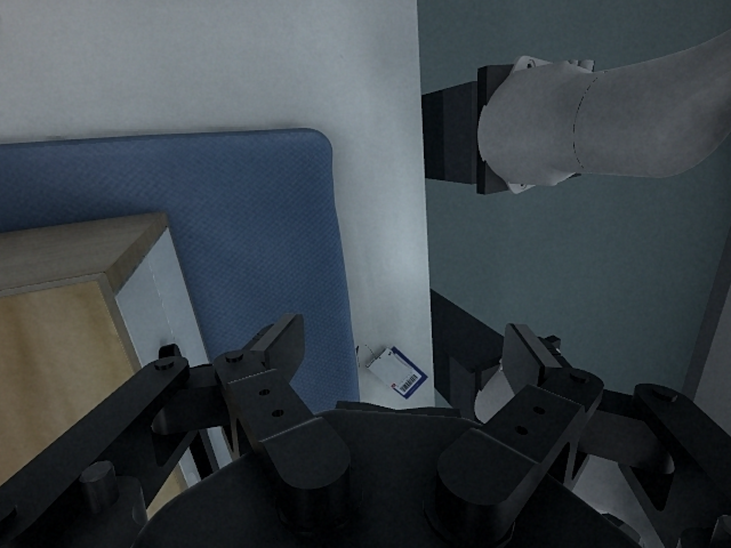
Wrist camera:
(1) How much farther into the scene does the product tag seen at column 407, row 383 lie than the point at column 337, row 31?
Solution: In this image, the product tag seen at column 407, row 383 is behind the point at column 337, row 31 by roughly 0.206 meters.
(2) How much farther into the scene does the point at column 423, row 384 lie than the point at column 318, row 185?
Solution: In this image, the point at column 423, row 384 is behind the point at column 318, row 185 by roughly 0.218 meters.
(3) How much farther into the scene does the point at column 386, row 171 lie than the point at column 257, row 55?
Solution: In this image, the point at column 386, row 171 is behind the point at column 257, row 55 by roughly 0.093 meters.
